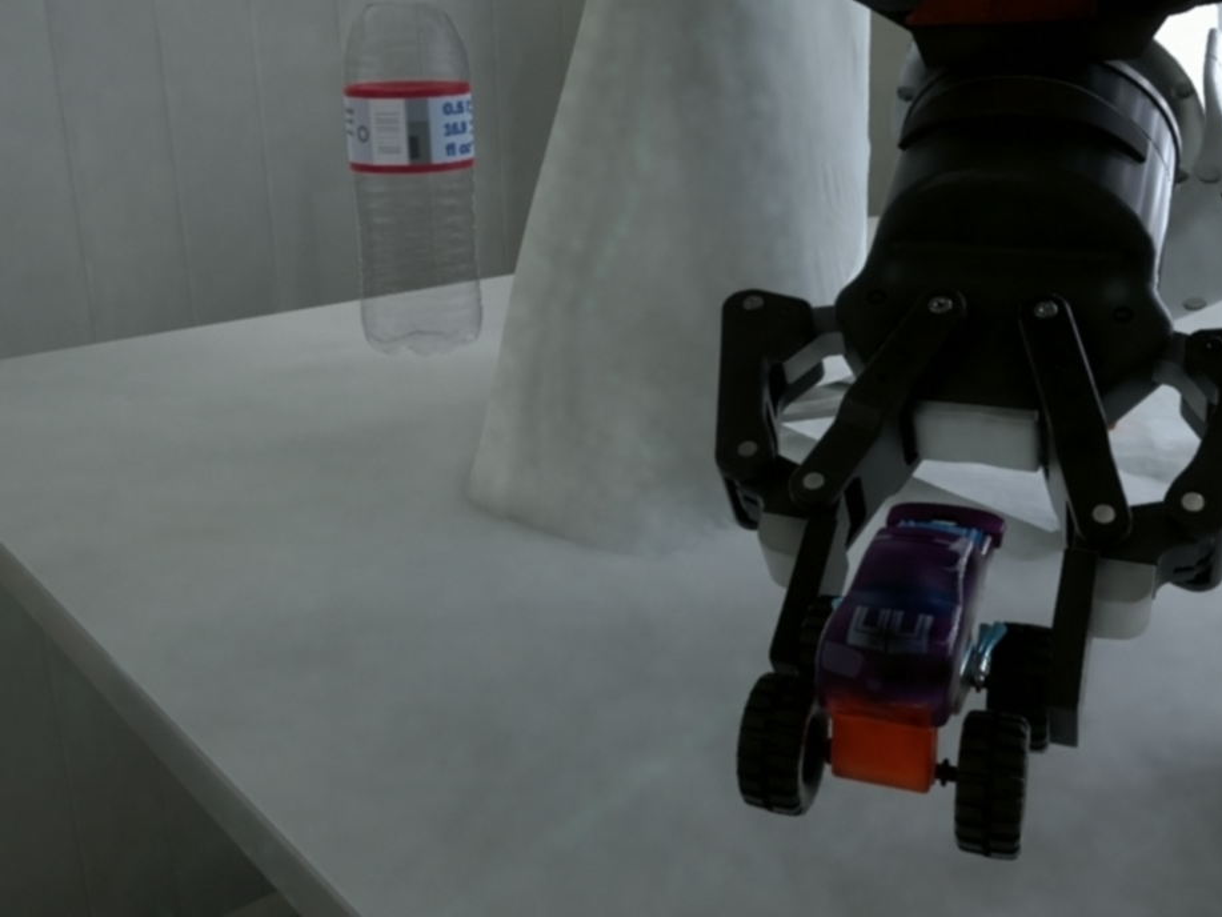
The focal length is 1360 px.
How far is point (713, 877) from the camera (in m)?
0.294
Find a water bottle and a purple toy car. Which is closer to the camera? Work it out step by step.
Water bottle: at (409, 44), depth ≈ 65.8 cm
Purple toy car: at (909, 604), depth ≈ 25.3 cm
Comparison: 25.3 < 65.8
Answer: purple toy car
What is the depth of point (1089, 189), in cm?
32.7
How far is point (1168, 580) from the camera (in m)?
0.299
